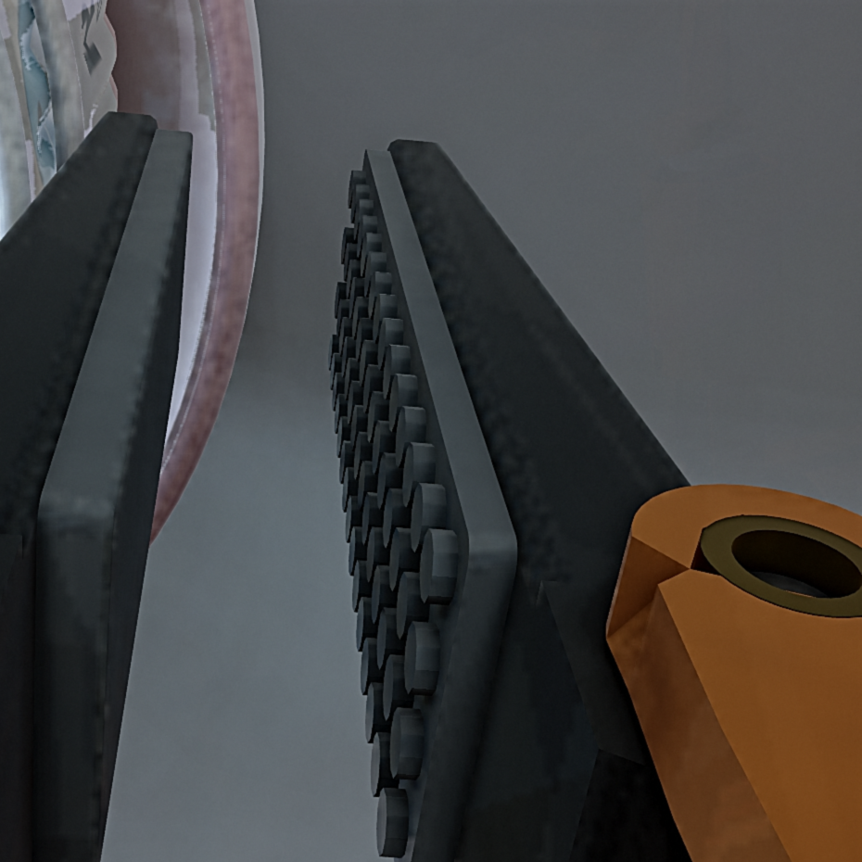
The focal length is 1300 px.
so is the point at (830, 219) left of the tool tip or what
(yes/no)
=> No
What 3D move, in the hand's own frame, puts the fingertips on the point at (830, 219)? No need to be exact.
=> You'd move 8 centimetres to the right, 2 centimetres down and 8 centimetres forward.
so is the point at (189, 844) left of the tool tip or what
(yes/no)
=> Yes
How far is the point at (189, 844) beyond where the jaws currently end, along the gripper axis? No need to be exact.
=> 9 centimetres ahead.
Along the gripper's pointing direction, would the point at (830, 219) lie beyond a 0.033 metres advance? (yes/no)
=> Yes
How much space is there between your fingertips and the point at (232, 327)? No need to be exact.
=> The gap is 1 centimetre.
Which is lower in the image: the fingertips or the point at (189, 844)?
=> In the image, the point at (189, 844) appears lower than the fingertips.
